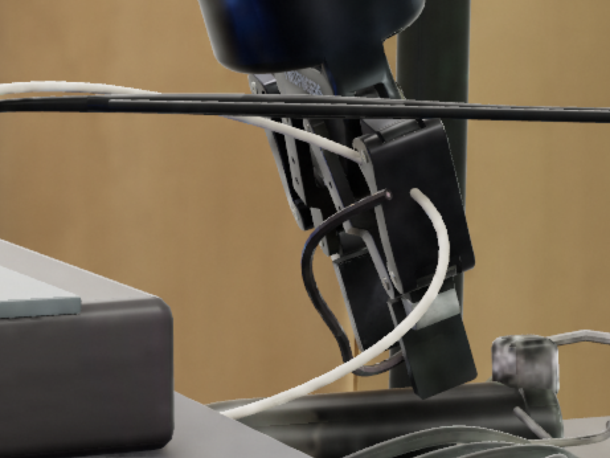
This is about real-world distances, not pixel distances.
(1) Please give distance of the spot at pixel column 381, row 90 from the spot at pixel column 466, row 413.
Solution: around 0.14 m
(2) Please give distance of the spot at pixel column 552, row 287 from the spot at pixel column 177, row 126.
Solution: around 0.32 m
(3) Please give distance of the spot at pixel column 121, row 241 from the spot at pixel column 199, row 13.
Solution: around 0.16 m
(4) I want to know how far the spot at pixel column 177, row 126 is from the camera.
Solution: around 2.81 m
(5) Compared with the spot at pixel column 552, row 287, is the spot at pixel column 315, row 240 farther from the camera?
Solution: no
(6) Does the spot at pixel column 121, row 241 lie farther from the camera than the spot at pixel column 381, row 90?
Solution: yes
